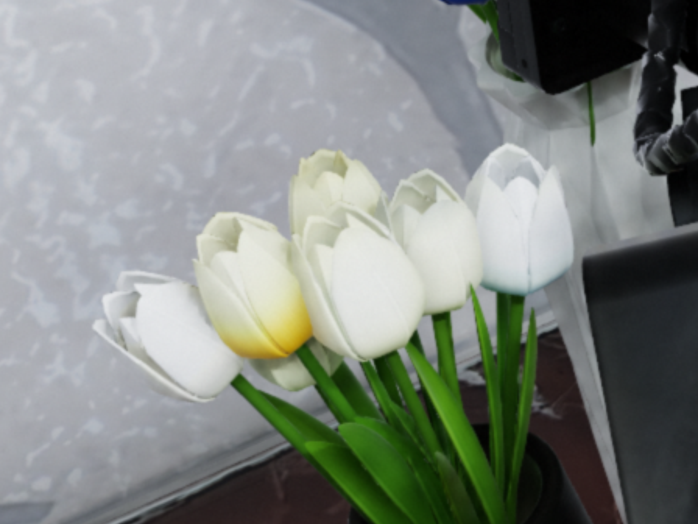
(1) Guess how far the ivory tulip at pixel [363, 292] is from the lens.
Solution: About 80.7 centimetres.
(2) Guess how far the white tulip at pixel [162, 340] is from the lens.
Solution: About 81.8 centimetres.
(3) Guess how far the cream tulip at pixel [229, 283] is from the lens.
Solution: About 81.1 centimetres.
(4) Guess how far the spot at [575, 158] is from the lens.
Solution: About 101.7 centimetres.
(5) Guess how far the spot at [410, 421] is from the lens.
Solution: About 85.8 centimetres.
